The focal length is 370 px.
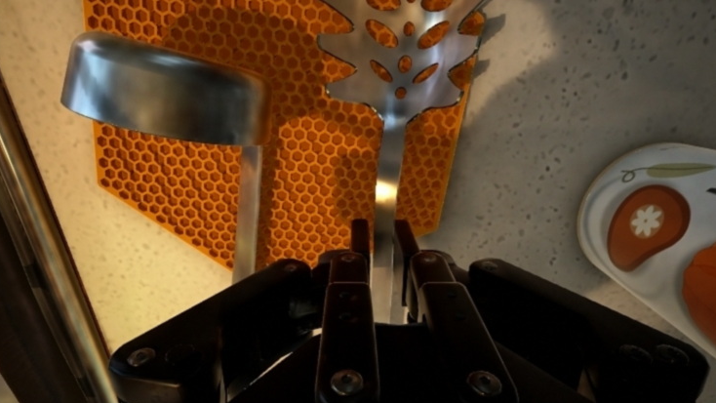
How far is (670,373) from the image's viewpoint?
75 millimetres

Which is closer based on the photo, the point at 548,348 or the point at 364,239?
the point at 548,348

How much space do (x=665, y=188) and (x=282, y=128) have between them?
6.34 inches

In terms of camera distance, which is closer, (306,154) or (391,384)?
(391,384)

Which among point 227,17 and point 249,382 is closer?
point 249,382

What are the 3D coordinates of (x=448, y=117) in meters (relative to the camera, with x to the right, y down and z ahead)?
(0.041, -0.038, 0.169)

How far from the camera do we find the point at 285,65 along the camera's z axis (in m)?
0.162

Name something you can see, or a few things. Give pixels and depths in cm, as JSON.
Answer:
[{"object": "pasta server", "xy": [445, 55], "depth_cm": 14.8}, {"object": "steel ladle", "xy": [103, 82], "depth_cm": 10.2}]

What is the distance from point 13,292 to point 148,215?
69 millimetres

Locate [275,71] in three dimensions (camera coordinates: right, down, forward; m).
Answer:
(-0.037, -0.058, 0.165)

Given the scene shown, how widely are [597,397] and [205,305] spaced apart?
3.73 inches

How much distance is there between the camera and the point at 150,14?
16.2 cm

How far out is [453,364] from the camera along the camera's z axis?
0.072 m

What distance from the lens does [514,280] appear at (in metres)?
0.110

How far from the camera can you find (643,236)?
0.148m

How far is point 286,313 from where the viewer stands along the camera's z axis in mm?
116

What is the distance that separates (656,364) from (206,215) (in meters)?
0.178

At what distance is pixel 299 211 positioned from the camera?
18.4 cm
